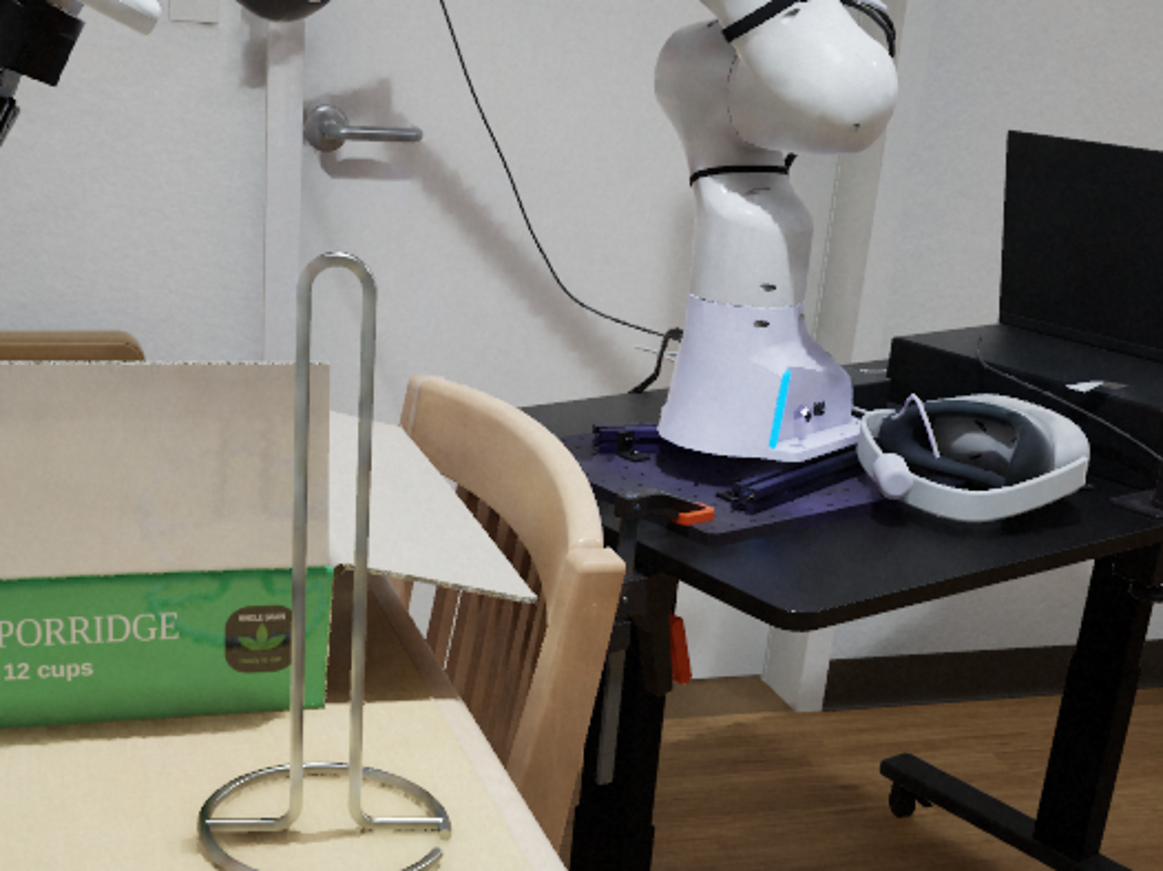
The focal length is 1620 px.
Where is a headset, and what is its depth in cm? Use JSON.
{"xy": [993, 429], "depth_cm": 160.1}
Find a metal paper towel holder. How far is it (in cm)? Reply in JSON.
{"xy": [299, 684], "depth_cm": 83.5}
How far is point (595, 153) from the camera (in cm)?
252.8
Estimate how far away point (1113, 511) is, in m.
1.60
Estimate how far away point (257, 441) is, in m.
0.91
